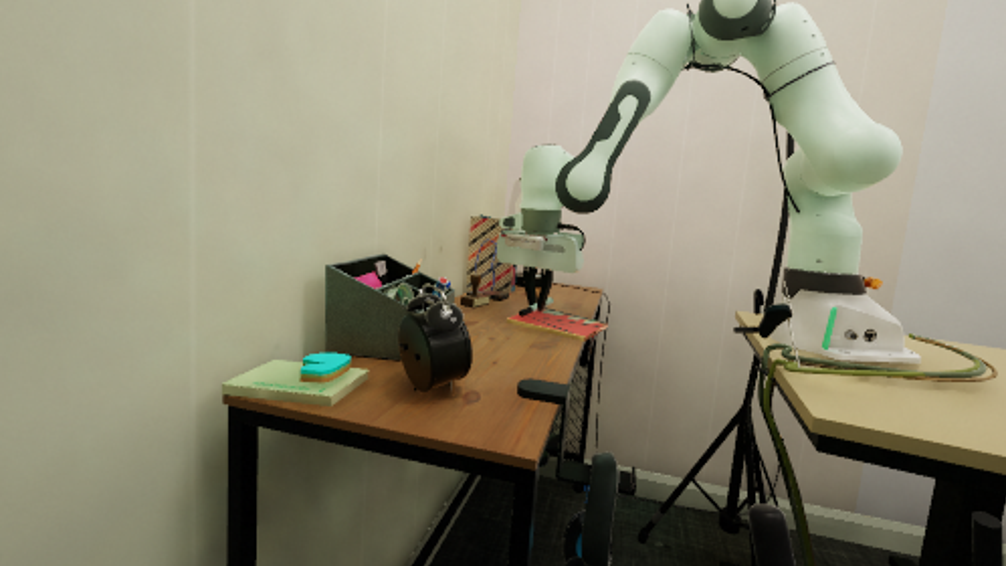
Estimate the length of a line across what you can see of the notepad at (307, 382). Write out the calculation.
True size ≈ 13.2 cm
Endpoints: (236, 375), (353, 388)
Apparent size = sqrt((353 - 236)^2 + (388 - 375)^2) = 118 px
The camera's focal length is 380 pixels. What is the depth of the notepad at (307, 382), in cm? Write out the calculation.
Depth = focal length * true size / apparent size = 380 * 13.2 / 118 = 42.5 cm
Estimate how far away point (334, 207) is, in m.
0.60
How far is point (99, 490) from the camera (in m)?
0.36
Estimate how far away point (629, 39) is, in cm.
129.3
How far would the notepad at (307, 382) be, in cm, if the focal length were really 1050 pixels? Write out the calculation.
Depth = focal length * true size / apparent size = 1050 * 13.2 / 118 = 117.5 cm
